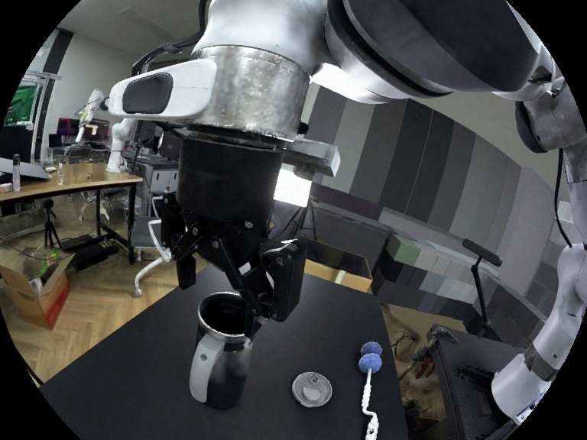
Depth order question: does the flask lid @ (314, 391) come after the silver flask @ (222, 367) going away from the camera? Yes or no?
yes
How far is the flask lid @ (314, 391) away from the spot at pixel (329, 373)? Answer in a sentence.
From the flask lid @ (314, 391) to the spot at pixel (329, 373) it is 8.7cm.
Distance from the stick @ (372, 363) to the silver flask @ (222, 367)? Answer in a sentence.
The stick @ (372, 363) lies at a distance from the silver flask @ (222, 367) of about 38.0cm.
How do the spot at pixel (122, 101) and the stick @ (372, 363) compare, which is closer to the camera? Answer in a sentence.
Of the spot at pixel (122, 101) and the stick @ (372, 363), the shallower in depth is the spot at pixel (122, 101).
